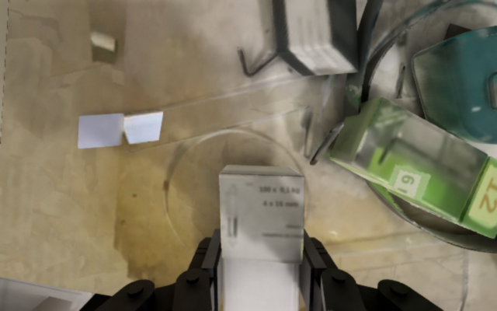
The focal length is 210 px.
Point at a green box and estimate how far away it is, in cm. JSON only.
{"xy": [469, 193], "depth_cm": 10.6}
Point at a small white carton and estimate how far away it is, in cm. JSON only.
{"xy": [265, 217], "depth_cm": 9.6}
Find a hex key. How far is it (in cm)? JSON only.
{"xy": [257, 68], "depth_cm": 13.4}
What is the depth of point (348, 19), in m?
0.108
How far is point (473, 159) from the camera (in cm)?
10.4
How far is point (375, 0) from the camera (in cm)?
10.3
